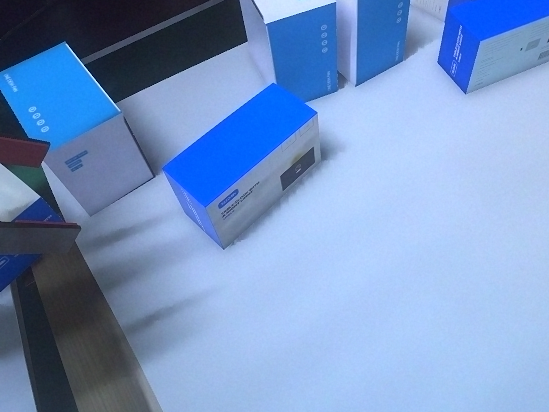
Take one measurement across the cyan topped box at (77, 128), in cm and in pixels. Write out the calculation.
Actual size: about 19.5 cm
Edges: (33, 56), (120, 198)
Size in pixels = sqrt((120 - 33)^2 + (198 - 56)^2) = 167 px
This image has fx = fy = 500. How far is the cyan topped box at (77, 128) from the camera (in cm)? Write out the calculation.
Depth = focal length * actual size / size in pixels = 500 * 19.5 / 167 = 58.4 cm
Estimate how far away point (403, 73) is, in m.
0.72
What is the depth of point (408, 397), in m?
0.47
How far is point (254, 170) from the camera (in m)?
0.52
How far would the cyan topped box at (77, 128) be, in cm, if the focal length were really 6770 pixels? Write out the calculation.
Depth = focal length * actual size / size in pixels = 6770 * 19.5 / 167 = 790.5 cm
